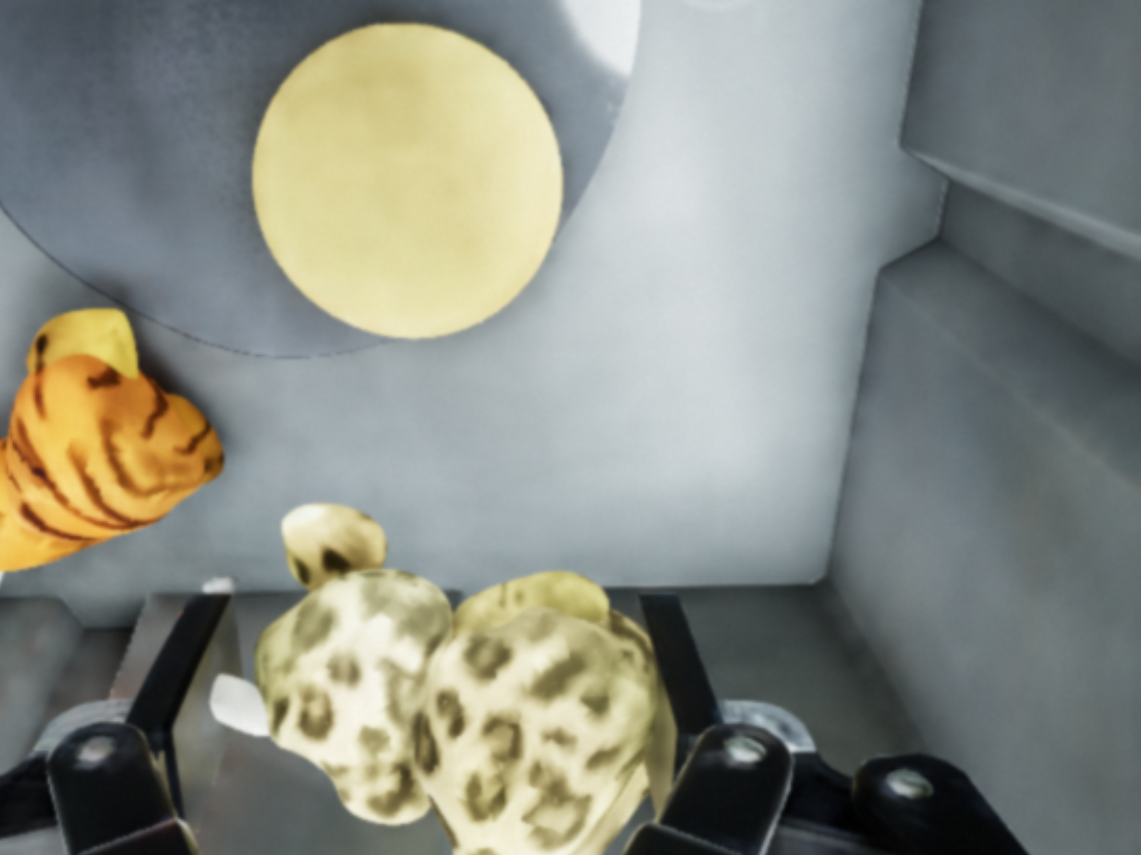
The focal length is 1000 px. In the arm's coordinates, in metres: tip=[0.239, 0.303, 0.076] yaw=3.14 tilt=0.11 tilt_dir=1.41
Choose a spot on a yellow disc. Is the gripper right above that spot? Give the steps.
Yellow disc: pixel (378, 124)
Spot straight below the gripper: (454, 390)
Error right in the picture ≈ -0.016 m
Error up in the picture ≈ 0.068 m
Picture right, in the arm's axes = (cos(yaw), sin(yaw)) = (cos(3.14), sin(3.14)) = (-1.000, 0.002)
Picture up, in the arm's axes = (-sin(yaw), cos(yaw)) = (-0.002, -1.000)
Move = error right × picture right + error up × picture up = -0.016 × (-1.000, 0.002) + 0.068 × (-0.002, -1.000) = (0.016, -0.068) m
New position = tip + move = (0.239, 0.303) + (0.016, -0.068) = (0.255, 0.235) m
Distance to move = √(0.016² + (-0.068)²) = 0.070 m
Lined up (within 0.02 m)? 0.070 ≥ 0.02, so no
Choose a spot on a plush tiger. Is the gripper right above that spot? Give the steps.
Plush tiger: pixel (65, 497)
Spot straight below the gripper: (454, 390)
Error right in the picture ≈ -0.089 m
Error up in the picture ≈ -0.009 m
Picture right, in the arm's axes = (cos(yaw), sin(yaw)) = (cos(3.14), sin(3.14)) = (-1.000, 0.002)
Picture up, in the arm's axes = (-sin(yaw), cos(yaw)) = (-0.002, -1.000)
Move = error right × picture right + error up × picture up = -0.089 × (-1.000, 0.002) + (-0.009) × (-0.002, -1.000) = (0.089, 0.009) m
New position = tip + move = (0.239, 0.303) + (0.089, 0.009) = (0.328, 0.312) m
Distance to move = √(0.089² + 0.009²) = 0.089 m
Lined up (within 0.02 m)? 0.089 ≥ 0.02, so no
